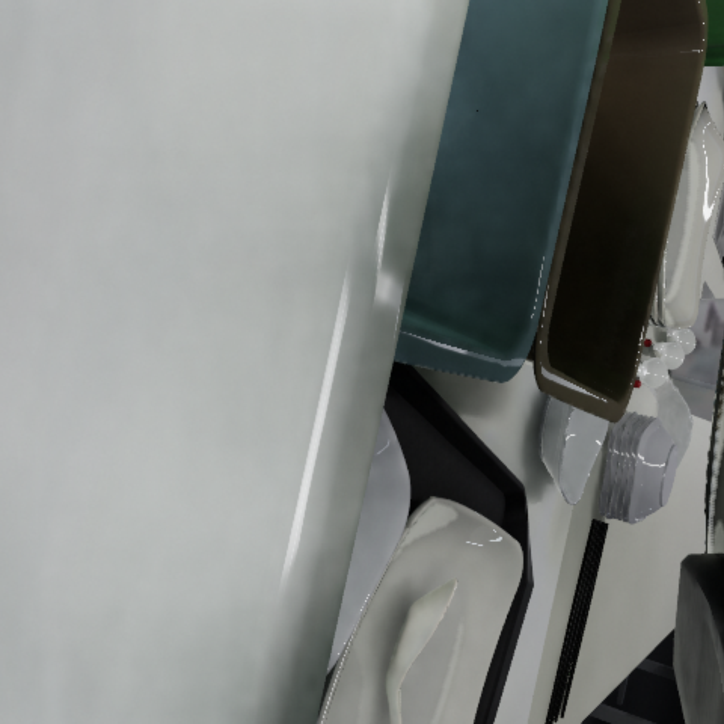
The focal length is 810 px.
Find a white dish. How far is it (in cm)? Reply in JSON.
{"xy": [662, 459], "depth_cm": 92.7}
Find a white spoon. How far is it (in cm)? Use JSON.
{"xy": [406, 650], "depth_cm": 46.8}
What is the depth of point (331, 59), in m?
0.134
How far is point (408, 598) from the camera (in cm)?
49.5
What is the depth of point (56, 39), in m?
0.157
